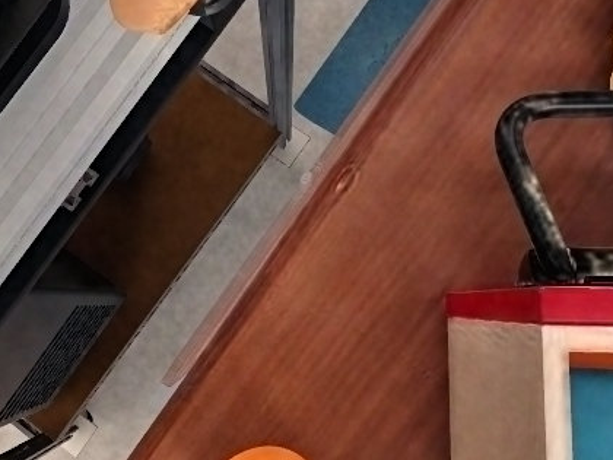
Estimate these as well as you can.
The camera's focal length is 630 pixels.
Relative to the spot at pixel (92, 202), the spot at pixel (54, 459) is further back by 22.9 in.
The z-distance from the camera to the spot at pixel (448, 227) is 9.2 in.
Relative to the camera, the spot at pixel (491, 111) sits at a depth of 9.4 in.
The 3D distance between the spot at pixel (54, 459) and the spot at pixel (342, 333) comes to 30.3 in.
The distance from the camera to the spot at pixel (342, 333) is 9.0 in.
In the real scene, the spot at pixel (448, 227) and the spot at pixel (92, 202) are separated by 5.7 in, point to point.
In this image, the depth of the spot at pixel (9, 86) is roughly 8.5 in.
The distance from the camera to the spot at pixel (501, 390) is 6.8 in.
